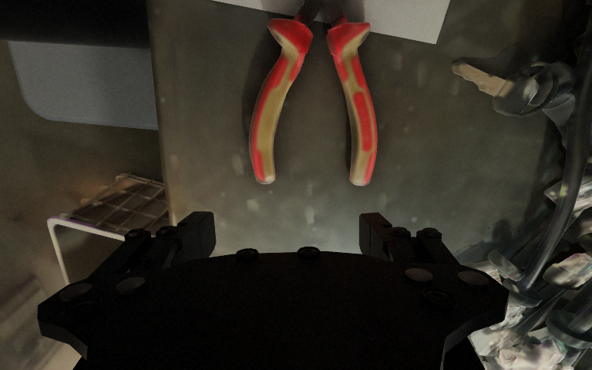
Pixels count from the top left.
The distance from the spot at column 575, row 89 to the red handled pliers at column 295, row 32 is 14.4 centimeters.
Comparing how far the spot at column 65, row 52 and the red handled pliers at column 295, row 32 are from the camera, the nearer is the red handled pliers at column 295, row 32.
The estimated depth of the spot at column 426, row 35 from the camera is 15.2 centimeters.
